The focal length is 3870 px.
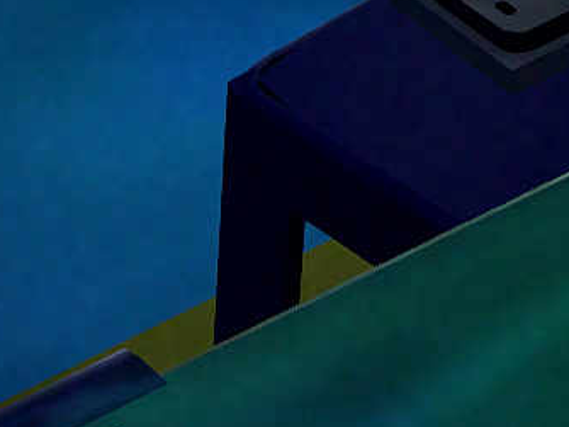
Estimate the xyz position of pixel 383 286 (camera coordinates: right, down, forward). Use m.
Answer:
(0.036, 0.027, 1.410)

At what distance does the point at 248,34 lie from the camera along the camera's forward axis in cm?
282.2

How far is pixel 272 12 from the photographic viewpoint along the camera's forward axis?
2841mm

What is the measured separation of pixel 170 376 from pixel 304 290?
3.971 ft

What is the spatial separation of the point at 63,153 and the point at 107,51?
0.12m

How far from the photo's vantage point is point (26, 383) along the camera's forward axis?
2.54 metres

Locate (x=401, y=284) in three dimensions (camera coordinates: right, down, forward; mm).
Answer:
(43, 26, 1410)

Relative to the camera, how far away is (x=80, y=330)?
2573mm

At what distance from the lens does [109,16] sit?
2853mm

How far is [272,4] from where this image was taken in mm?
2850

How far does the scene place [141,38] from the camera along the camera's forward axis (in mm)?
2828

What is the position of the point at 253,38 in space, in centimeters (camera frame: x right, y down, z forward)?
(-2.2, -12.7, 281.8)

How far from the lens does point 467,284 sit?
1408 millimetres

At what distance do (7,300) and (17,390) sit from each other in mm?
94

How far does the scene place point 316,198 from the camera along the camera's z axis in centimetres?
199.8

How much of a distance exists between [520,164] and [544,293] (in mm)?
550
